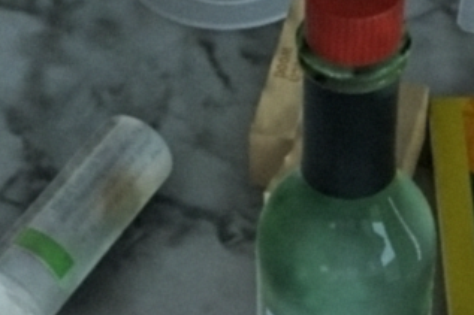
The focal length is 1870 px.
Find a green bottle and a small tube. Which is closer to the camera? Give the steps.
Green bottle: pixel (376, 239), depth ≈ 47.9 cm
Small tube: pixel (130, 170), depth ≈ 61.6 cm
Compare the depths: 47.9 < 61.6
Answer: green bottle
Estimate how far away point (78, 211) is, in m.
0.60
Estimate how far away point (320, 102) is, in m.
0.45
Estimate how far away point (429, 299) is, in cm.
50.7
